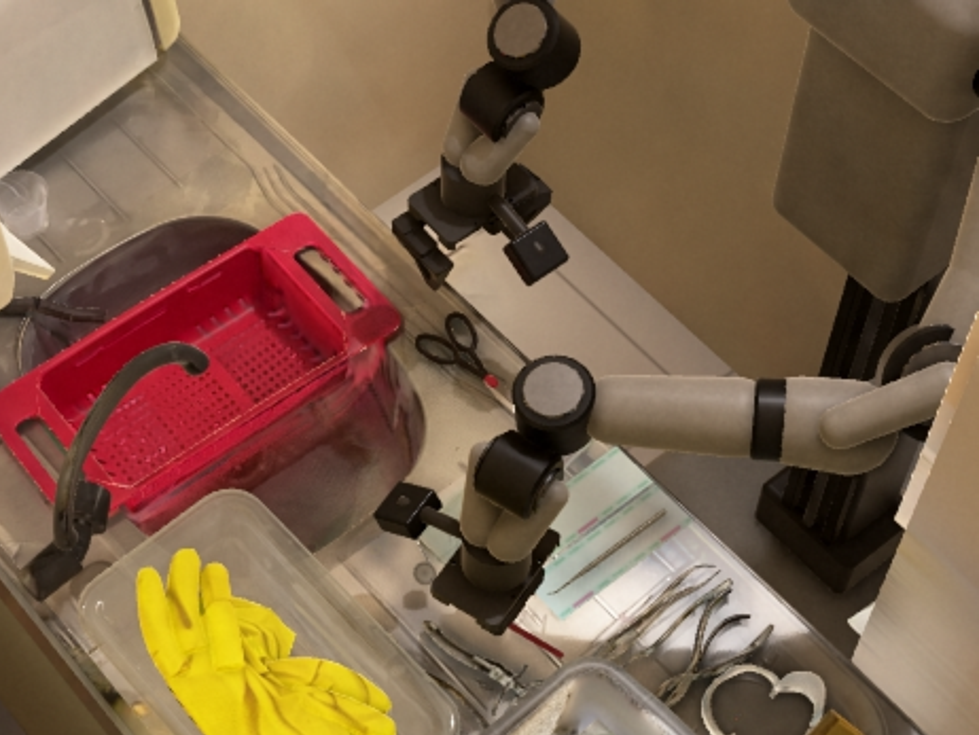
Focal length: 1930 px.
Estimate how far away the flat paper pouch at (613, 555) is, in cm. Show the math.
Physical size: about 4.8 cm
Endpoints: (593, 529), (625, 571)
Apparent size = sqrt((625 - 593)^2 + (571 - 529)^2) = 53 px
Distance from the camera = focal length * physical size / apparent size = 1930 * 4.8 / 53 = 174.8 cm
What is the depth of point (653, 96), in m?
2.629
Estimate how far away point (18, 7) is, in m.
1.786
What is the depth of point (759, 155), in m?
2.501
